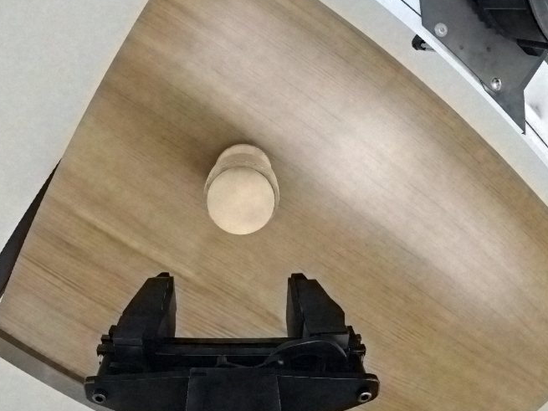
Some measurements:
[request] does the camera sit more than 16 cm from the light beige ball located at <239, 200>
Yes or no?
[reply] yes
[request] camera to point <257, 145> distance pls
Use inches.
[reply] From the lens, point <257, 145> is about 12.1 in away.
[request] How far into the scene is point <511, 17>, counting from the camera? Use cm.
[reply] Looking through the camera, point <511, 17> is about 24.2 cm away.
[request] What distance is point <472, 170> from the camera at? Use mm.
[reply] Looking through the camera, point <472, 170> is about 324 mm away.
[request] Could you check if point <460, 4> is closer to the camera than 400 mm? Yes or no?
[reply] yes
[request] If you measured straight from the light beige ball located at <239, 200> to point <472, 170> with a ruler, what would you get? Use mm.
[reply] The estimated distance from point <472, 170> to the light beige ball located at <239, 200> is 201 mm.
